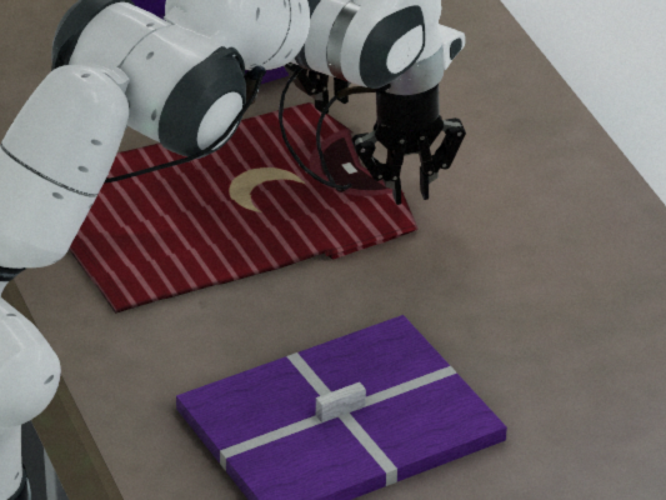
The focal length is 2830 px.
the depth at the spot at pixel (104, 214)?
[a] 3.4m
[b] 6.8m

a

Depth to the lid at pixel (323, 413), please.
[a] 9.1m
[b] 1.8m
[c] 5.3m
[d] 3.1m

d

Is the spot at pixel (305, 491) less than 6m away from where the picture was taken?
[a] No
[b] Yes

b

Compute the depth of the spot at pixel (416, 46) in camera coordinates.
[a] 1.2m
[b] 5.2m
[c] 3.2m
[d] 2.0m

c

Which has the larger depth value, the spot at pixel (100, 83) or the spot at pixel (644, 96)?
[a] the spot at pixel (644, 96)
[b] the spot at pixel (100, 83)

a

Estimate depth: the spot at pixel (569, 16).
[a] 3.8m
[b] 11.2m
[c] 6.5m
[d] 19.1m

a

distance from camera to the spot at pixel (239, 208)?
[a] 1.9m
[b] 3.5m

b

